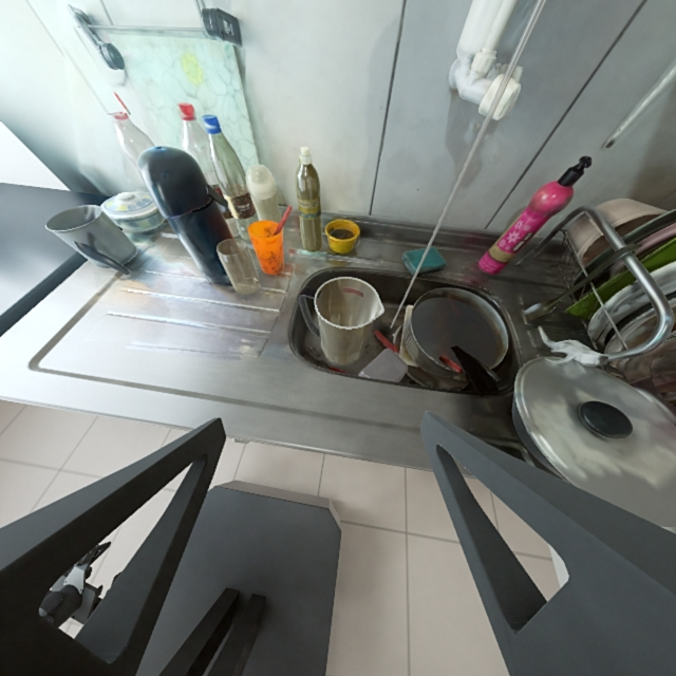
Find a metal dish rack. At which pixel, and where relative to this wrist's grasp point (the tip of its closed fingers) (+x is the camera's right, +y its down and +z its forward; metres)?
(663, 319), offset (0.493, -0.071, 0.198)

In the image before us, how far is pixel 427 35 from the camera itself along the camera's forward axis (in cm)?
35.0

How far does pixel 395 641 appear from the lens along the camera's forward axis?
80.5 cm

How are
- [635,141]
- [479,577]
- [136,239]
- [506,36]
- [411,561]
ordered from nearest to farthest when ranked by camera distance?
[479,577]
[506,36]
[635,141]
[136,239]
[411,561]

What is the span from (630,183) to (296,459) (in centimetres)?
151.9

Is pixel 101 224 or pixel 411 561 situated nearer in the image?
pixel 101 224

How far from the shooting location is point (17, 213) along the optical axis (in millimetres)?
634

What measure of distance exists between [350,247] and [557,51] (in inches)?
18.92

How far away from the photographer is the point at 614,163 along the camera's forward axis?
0.448 m

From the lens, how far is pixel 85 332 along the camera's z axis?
460mm

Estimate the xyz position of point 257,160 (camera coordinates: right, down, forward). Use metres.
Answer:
(-0.210, -0.464, 0.522)

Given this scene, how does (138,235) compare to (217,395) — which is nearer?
(217,395)

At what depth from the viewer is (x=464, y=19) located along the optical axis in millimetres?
333

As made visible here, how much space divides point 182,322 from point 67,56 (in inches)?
23.95

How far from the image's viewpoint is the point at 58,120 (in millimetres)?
535

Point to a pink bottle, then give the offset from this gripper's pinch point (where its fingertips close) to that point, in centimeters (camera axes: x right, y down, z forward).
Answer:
(557, 202), offset (45.8, -32.3, 31.2)

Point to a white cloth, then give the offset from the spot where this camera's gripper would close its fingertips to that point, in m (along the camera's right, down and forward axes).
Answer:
(579, 350), offset (0.460, -0.020, 0.276)

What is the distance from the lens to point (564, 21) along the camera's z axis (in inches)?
12.66

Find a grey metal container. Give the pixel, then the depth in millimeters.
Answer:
(108, 241), 507 millimeters

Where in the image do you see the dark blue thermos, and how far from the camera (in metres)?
[198,216], 0.400 metres

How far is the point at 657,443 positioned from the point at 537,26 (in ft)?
2.243

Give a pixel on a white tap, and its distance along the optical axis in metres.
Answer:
(475,43), 0.309 metres

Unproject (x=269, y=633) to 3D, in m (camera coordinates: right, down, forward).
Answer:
(-0.221, 0.958, 0.650)
